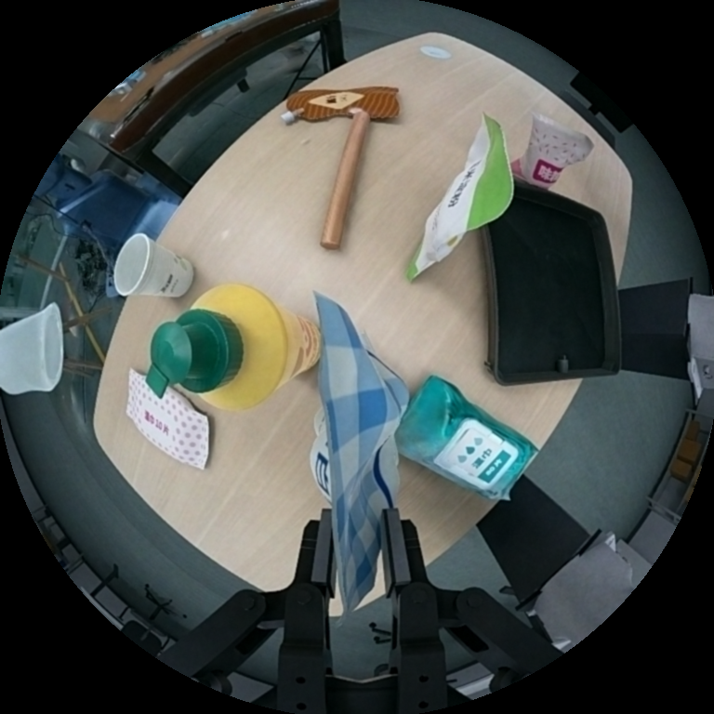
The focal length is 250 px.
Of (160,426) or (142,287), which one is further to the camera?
(160,426)

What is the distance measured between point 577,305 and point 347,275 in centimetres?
35.6

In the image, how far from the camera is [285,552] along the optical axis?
1.041 ft

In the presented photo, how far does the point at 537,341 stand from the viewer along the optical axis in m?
0.28

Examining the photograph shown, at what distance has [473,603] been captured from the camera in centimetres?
4.4

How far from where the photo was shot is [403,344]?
29.0cm

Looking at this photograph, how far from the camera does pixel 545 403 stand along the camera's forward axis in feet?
0.95

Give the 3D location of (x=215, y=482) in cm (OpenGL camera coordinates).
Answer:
(-22.0, -19.6, -31.0)

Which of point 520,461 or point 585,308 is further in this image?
point 585,308

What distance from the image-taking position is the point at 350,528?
0.233 ft

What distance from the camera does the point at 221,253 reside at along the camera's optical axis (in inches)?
11.27

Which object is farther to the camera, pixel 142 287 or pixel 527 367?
pixel 527 367

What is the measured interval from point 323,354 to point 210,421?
0.34 m

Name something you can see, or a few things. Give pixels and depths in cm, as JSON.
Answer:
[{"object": "black tray", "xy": [570, 284], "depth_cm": 27.4}, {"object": "white paper cup", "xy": [132, 271], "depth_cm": 22.0}, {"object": "brown sauce pouch", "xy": [310, 99], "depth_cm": 25.3}, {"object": "teal wet wipes pack", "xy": [480, 456], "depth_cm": 24.2}]

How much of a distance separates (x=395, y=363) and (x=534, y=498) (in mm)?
363

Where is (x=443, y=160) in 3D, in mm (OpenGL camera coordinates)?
(127, 287, -270)

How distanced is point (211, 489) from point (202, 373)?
36.5 centimetres

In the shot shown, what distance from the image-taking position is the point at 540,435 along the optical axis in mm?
294
